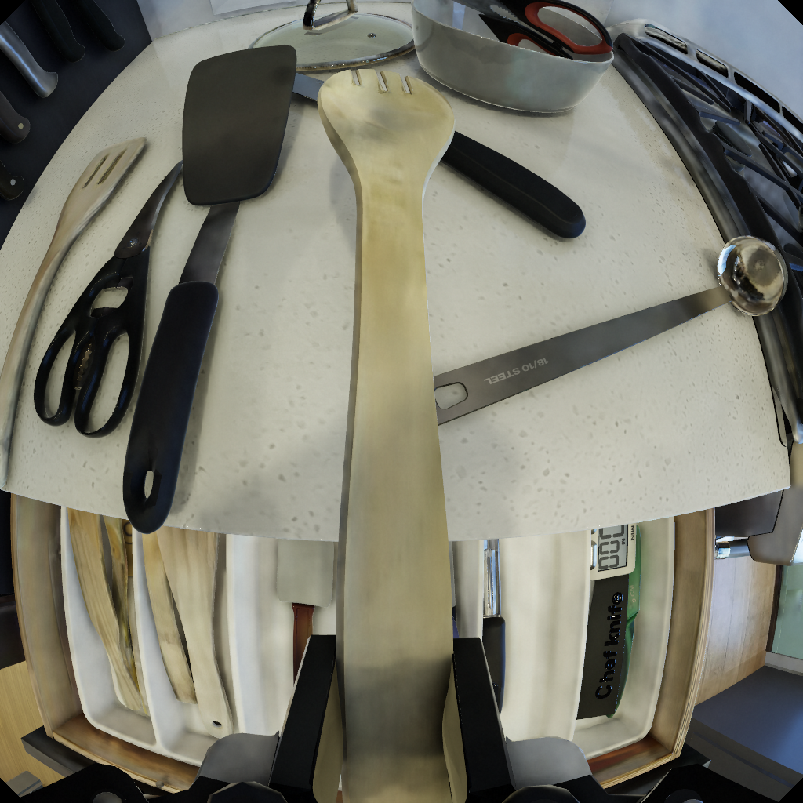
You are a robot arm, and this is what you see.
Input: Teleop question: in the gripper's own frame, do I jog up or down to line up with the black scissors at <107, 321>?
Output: In the end effector's frame, the vertical direction toward the black scissors at <107, 321> is up.
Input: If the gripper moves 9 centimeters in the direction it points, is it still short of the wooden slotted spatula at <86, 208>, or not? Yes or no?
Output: yes
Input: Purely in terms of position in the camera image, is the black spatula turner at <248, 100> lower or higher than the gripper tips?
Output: The black spatula turner at <248, 100> is higher in the camera image.
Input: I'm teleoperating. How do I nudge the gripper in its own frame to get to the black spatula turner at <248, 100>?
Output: It's 0.097 meters left, 0.235 meters up and 0.137 meters forward.
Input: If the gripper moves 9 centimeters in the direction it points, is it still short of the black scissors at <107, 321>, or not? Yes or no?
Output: yes
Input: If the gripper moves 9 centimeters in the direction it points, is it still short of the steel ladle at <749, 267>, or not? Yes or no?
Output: yes
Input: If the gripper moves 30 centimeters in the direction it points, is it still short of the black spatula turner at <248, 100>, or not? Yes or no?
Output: no
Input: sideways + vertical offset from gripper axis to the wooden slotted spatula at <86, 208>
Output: Aligning the claw with the wooden slotted spatula at <86, 208> in the gripper's own frame takes 0.232 meters left and 0.184 meters up.
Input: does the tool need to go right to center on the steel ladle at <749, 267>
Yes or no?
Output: yes
